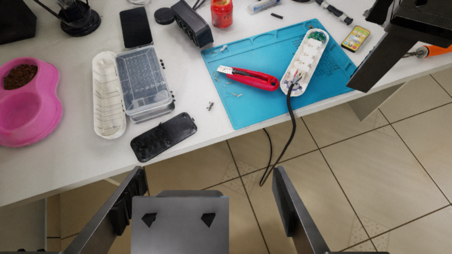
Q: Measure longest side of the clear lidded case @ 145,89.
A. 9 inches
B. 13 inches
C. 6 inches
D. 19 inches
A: C. 6 inches
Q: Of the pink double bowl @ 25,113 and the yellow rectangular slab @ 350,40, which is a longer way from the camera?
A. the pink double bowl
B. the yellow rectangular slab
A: B. the yellow rectangular slab
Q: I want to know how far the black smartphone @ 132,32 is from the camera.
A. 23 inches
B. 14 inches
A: A. 23 inches
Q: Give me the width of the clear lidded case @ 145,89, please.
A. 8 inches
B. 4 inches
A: B. 4 inches
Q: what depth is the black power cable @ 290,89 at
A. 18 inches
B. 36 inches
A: A. 18 inches
